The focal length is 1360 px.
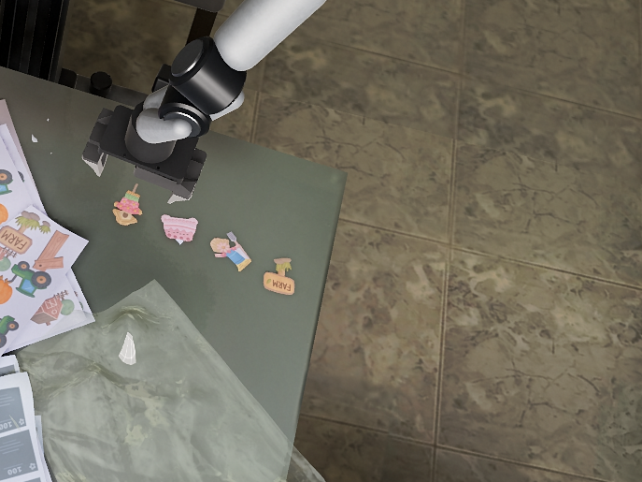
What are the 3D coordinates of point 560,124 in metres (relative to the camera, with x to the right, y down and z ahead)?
(0.513, -0.249, 2.959)

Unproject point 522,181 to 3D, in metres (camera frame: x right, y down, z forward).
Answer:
(0.419, -0.125, 2.861)

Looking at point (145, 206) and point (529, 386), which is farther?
point (529, 386)

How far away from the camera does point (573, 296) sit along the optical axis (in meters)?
2.76

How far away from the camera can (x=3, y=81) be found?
5.664 ft

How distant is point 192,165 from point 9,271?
25.7 cm

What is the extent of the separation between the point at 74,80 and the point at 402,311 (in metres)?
0.78

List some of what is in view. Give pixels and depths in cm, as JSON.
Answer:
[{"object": "clear plastic bag", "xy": [114, 426], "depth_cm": 154.2}]

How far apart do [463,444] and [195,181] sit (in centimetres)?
115.8

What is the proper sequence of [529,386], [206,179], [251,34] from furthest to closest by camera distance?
[529,386] > [206,179] > [251,34]

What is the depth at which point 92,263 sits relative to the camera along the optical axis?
64.66 inches

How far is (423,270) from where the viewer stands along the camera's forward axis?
8.830ft

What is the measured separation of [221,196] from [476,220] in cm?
113.5

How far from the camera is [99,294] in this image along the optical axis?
1626mm

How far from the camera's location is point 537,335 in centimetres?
269.4

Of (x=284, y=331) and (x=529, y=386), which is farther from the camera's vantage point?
(x=529, y=386)

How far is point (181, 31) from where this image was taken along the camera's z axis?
280.2 centimetres

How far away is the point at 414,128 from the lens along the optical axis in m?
2.85
